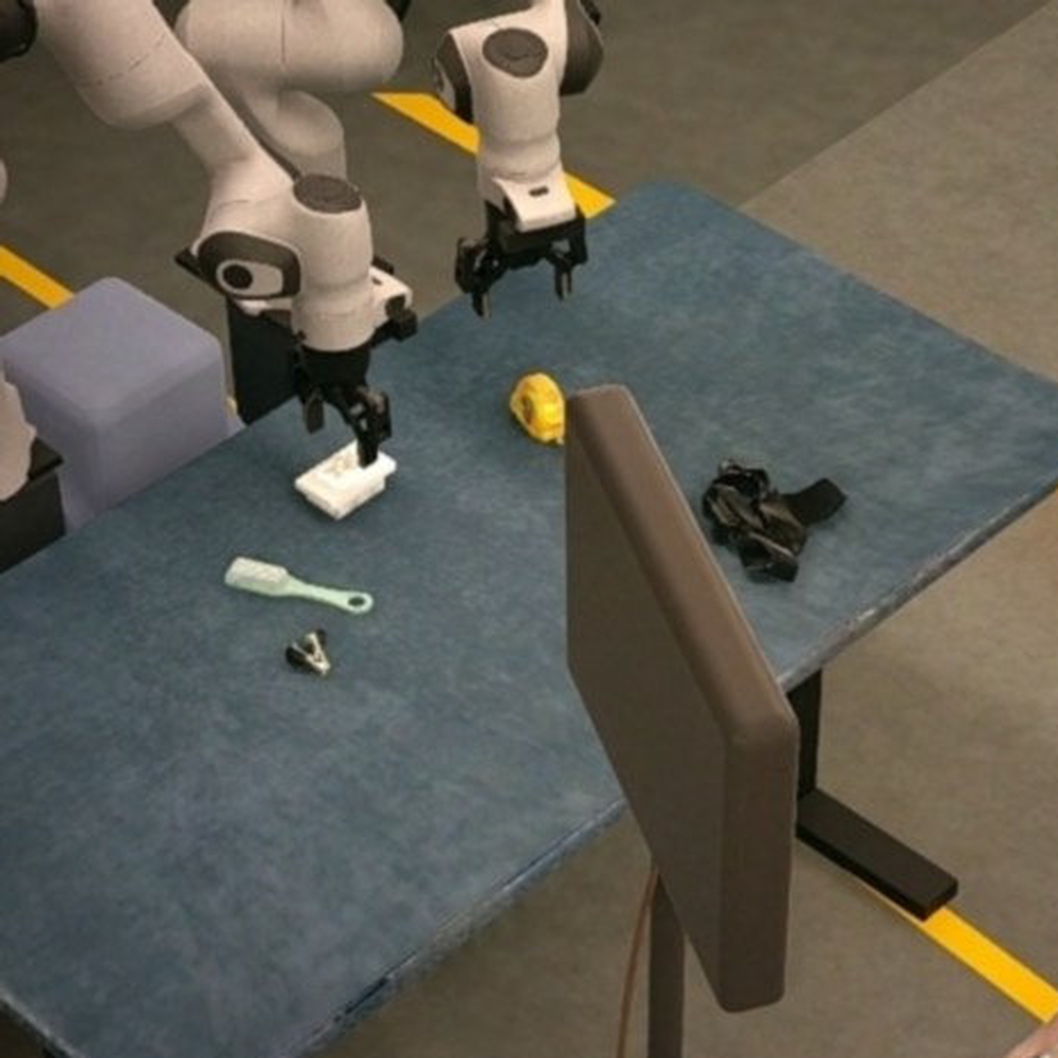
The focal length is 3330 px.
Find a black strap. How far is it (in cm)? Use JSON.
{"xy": [749, 519], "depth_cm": 362.4}
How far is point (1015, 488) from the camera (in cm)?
373.0
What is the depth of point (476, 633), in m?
3.529
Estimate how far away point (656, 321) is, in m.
3.943
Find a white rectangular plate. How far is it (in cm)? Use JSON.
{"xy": [346, 476], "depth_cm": 366.4}
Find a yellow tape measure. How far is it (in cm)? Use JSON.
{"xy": [535, 401], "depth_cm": 373.6}
